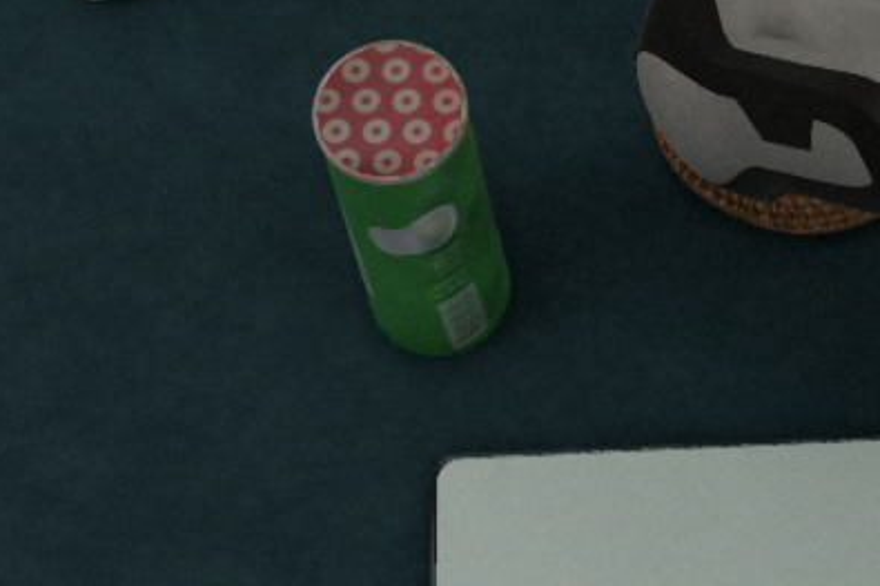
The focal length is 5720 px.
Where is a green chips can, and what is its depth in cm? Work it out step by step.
Location: (462, 288)
Edges: (359, 265), (496, 226)
Size in pixels = √((496 − 359)² + (265 − 226)²) = 142 px
Real size ≈ 6.6 cm
Distance = focal length × real size ÷ size in pixels = 5720 × 6.6 ÷ 142 = 265.9 cm
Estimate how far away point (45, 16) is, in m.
2.828
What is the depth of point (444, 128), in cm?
253.9
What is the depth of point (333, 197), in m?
2.761
